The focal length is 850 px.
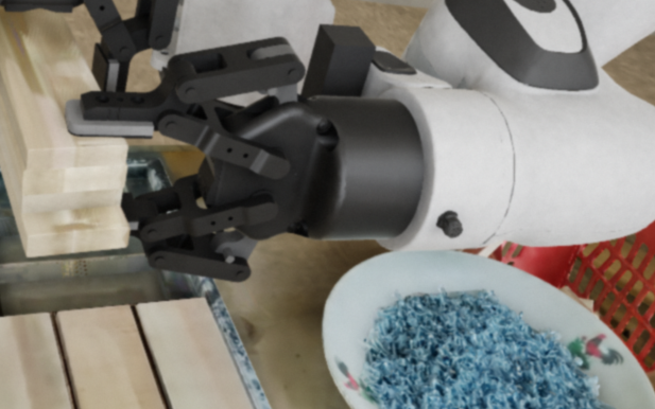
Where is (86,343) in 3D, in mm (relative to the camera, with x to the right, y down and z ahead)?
(-141, 82, 490)

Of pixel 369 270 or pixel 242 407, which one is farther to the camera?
pixel 369 270

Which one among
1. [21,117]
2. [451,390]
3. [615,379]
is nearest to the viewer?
[21,117]

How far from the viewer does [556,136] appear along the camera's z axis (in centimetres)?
45.8

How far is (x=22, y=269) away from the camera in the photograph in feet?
1.759

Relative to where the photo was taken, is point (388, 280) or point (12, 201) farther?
point (388, 280)

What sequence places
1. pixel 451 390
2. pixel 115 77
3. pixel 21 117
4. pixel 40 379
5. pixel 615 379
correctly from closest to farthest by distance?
pixel 21 117 < pixel 115 77 < pixel 40 379 < pixel 451 390 < pixel 615 379

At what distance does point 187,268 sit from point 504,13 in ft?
0.747

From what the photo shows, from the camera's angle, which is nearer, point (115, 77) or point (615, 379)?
point (115, 77)

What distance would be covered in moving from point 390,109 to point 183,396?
7.85 inches

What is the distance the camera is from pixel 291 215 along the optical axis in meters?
0.440

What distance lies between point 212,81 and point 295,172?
73 mm

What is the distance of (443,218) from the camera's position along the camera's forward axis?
1.407 feet

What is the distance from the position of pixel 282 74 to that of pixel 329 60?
89 millimetres

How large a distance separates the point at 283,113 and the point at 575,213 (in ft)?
0.563

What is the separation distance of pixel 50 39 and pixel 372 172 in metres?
0.180

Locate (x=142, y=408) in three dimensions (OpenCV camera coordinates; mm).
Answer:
(-102, 113, 464)

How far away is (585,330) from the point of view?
60.6 cm

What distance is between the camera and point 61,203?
37.5 centimetres

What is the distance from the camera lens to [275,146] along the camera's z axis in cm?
40.8

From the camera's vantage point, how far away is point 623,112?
19.19 inches

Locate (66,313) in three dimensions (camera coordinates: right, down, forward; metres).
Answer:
(-0.158, 0.066, 0.505)

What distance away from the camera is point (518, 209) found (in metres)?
0.448
